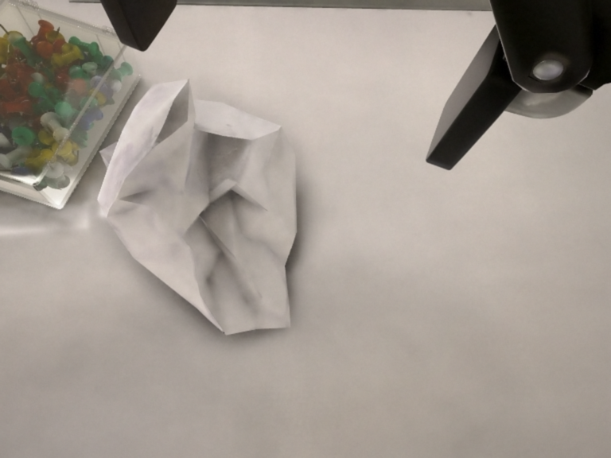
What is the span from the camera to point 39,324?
17.7 centimetres

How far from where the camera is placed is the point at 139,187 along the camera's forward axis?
0.147 meters

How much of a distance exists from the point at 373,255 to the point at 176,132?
117 millimetres

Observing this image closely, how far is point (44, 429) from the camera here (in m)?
0.163

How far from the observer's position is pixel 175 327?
7.28 inches

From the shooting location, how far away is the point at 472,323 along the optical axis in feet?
0.678

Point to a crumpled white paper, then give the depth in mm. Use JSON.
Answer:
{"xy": [194, 172], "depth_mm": 168}

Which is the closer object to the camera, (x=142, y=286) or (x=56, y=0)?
(x=142, y=286)

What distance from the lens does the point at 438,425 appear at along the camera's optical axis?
18.6cm

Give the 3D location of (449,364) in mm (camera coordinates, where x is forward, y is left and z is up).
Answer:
(197, -70, -66)

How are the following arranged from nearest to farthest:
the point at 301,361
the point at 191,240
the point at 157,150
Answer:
the point at 157,150 → the point at 191,240 → the point at 301,361

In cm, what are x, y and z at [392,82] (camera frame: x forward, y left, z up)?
(25.8, -5.5, 9.3)

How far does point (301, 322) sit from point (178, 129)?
0.341 feet

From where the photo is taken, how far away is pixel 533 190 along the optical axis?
0.243 metres

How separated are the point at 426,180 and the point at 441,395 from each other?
11.6 centimetres

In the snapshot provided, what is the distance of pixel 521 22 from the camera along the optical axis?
61 millimetres

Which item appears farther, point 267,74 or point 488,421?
point 267,74

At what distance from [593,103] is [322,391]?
0.870 feet
